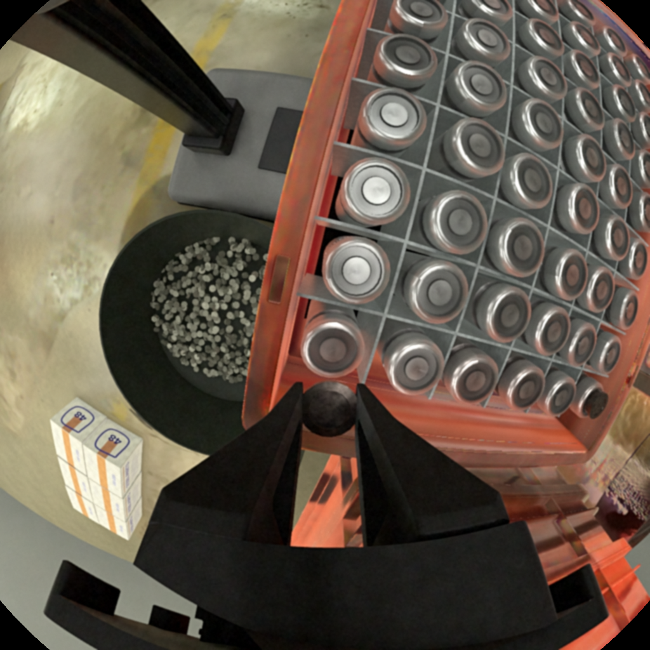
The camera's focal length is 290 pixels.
From where this photo was taken, how far away is the white carton near (110, 458)?
103.3 cm

How far is point (404, 221) from where the picture was taken?
14.9 cm

Given point (349, 181) and point (220, 342), return the one closer to the camera.
Point (349, 181)

